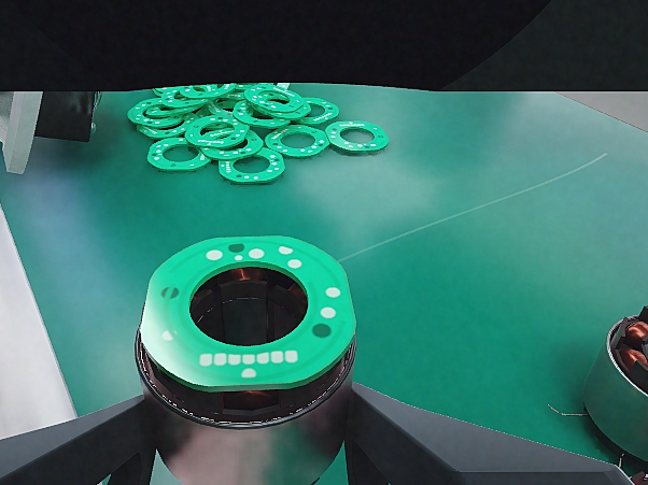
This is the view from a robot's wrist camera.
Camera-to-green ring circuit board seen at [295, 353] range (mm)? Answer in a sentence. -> The green ring circuit board seen at [295, 353] is at a depth of 104 mm.
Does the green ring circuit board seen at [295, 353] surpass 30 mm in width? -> Yes.
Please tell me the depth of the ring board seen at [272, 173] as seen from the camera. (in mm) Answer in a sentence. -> The distance from the camera to the ring board seen at [272, 173] is 352 mm.
